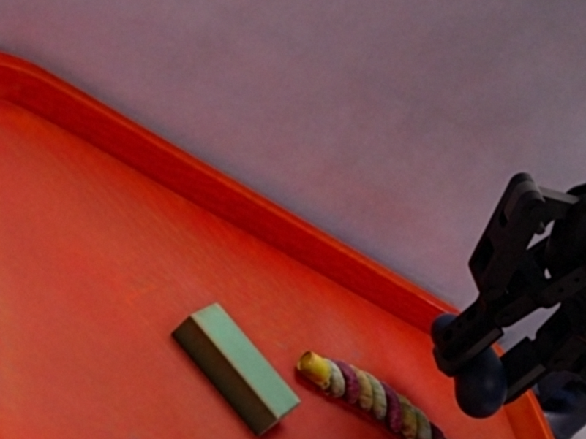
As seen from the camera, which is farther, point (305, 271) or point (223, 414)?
point (305, 271)

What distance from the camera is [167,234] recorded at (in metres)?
0.734

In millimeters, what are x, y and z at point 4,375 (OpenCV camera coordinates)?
(-109, 59, 563)

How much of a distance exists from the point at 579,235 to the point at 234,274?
171 mm

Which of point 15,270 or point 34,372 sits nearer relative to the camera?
point 34,372

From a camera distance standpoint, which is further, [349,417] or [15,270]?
[349,417]

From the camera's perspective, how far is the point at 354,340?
0.801 m

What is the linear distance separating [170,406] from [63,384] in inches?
2.34

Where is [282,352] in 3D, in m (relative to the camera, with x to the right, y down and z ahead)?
(-0.005, 0.065, 0.733)

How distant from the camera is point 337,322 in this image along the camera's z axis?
801mm

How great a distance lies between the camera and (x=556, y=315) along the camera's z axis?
0.764 metres

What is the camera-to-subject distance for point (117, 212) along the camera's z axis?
71.3 centimetres

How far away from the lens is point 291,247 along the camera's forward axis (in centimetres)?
81.6

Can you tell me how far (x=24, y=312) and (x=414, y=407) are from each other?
0.239m

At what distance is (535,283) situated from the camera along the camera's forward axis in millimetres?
727

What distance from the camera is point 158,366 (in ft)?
2.113

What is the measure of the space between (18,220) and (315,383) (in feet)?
0.567

